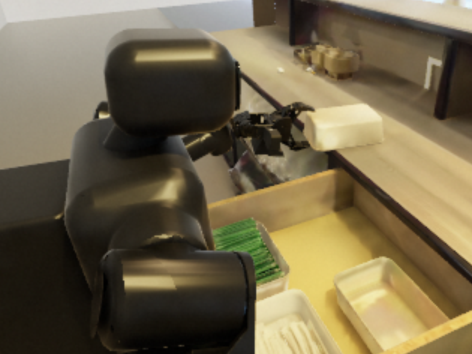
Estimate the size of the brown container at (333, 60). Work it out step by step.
Real size ~ 17.7 cm
Opposite edges: (319, 64), (359, 64)
Apparent size = 359 - 319 = 40 px
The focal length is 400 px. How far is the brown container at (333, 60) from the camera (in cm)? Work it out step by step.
Distance = focal length * real size / apparent size = 400 * 17.7 / 40 = 177.0 cm
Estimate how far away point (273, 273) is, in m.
0.896
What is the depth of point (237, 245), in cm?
98.8
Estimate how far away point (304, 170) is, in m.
1.570
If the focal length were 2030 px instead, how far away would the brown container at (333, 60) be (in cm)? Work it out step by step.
Distance = focal length * real size / apparent size = 2030 * 17.7 / 40 = 898.3 cm
